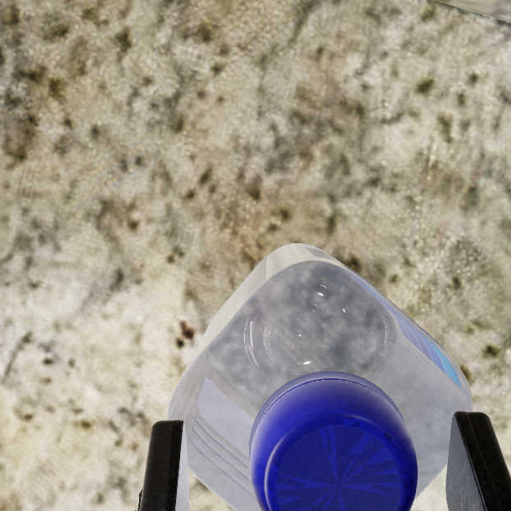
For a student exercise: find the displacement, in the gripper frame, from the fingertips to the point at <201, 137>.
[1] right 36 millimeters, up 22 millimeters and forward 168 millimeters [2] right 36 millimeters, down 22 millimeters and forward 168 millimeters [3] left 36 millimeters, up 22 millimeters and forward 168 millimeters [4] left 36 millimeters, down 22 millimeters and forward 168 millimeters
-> [3] left 36 millimeters, up 22 millimeters and forward 168 millimeters
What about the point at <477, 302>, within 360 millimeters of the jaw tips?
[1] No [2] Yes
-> [2] Yes
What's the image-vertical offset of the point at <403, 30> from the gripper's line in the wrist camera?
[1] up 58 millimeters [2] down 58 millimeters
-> [1] up 58 millimeters
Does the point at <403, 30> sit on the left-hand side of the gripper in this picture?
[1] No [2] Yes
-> [1] No
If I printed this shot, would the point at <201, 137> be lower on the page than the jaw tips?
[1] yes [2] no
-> [2] no
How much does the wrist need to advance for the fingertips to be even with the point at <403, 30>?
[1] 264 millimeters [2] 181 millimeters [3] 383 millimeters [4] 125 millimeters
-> [2] 181 millimeters
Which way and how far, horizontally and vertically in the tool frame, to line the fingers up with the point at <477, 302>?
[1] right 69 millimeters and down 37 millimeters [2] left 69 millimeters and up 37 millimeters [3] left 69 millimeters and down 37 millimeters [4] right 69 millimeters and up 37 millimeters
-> [1] right 69 millimeters and down 37 millimeters
